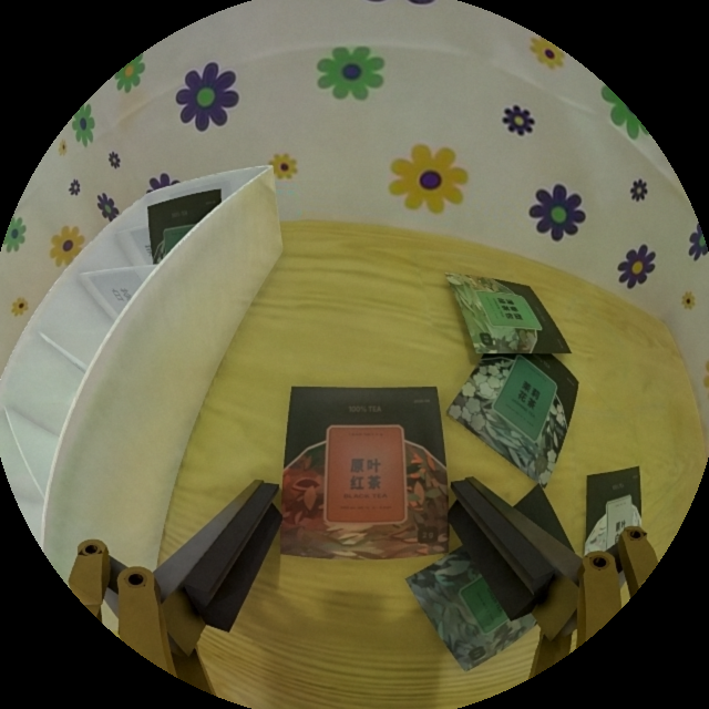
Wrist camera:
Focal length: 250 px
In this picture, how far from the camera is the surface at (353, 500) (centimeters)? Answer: 10.2 centimetres
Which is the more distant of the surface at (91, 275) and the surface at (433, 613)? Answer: the surface at (91, 275)
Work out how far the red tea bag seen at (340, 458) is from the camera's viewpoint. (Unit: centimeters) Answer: 11.2 centimetres
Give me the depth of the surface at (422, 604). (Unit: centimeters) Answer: 7.4 centimetres
